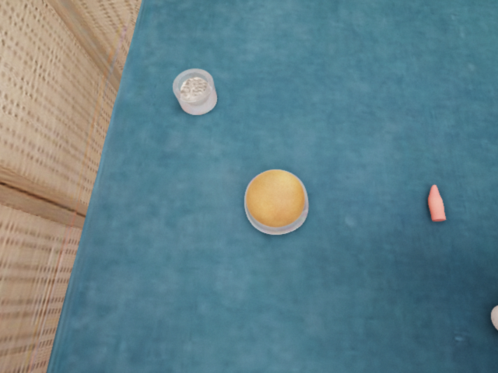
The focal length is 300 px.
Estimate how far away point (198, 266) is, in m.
0.39
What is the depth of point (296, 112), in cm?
46.0
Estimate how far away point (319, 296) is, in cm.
37.0
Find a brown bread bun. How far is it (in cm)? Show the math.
Pixel: (282, 198)
Endpoints: (245, 198), (304, 198)
Span in the image = 304 - 245 = 59 px
Physical span ≈ 7.4 cm
Depth = focal length × physical span / span in the image = 300 × 7.4 / 59 = 37.6 cm
